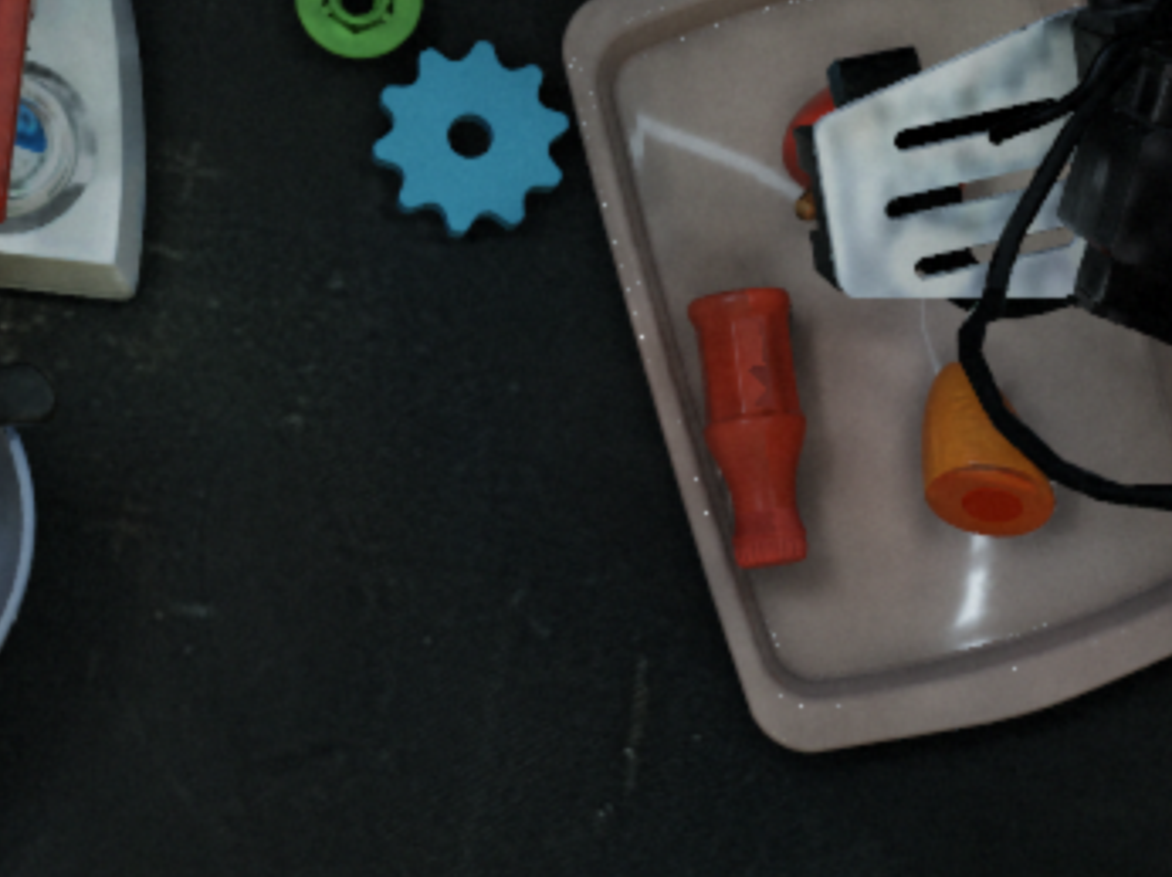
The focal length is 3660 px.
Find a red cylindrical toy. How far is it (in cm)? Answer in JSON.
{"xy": [743, 445], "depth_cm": 97.9}
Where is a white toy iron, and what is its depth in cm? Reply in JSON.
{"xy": [35, 204], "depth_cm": 95.6}
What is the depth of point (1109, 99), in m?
0.768
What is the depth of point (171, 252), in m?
0.989
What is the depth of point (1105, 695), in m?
1.011
